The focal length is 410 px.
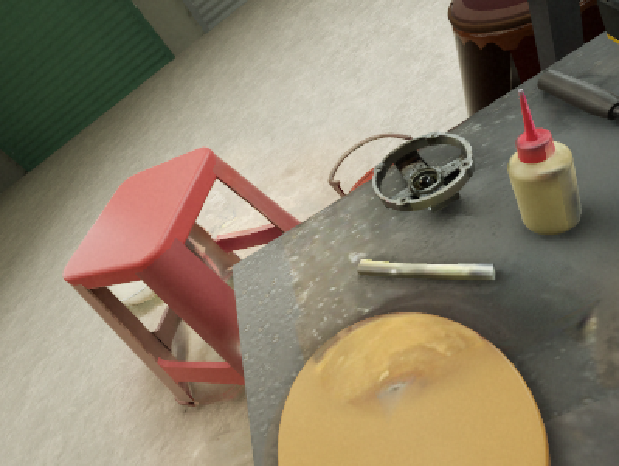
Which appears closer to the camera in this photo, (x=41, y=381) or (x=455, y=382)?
(x=455, y=382)

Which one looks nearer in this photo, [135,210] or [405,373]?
[405,373]

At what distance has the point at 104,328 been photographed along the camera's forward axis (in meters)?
1.515

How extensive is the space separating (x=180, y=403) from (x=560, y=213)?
1.013 m

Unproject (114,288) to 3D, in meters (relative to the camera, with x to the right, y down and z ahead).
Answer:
(-0.741, 0.205, 1.478)

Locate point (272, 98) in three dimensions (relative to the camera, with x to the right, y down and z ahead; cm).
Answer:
(-20.4, -69.6, 211.9)

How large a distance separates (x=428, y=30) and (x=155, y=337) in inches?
61.50

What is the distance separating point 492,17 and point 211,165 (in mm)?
603

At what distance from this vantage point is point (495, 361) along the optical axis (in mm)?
317

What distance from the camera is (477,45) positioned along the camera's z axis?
86.8 cm

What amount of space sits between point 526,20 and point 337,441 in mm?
791

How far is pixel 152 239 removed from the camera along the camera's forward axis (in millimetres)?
696

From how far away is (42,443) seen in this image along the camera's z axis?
1.258 meters

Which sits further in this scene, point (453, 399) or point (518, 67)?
point (518, 67)

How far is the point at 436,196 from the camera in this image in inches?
16.77

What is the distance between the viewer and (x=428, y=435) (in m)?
0.305

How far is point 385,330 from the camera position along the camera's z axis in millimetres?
377
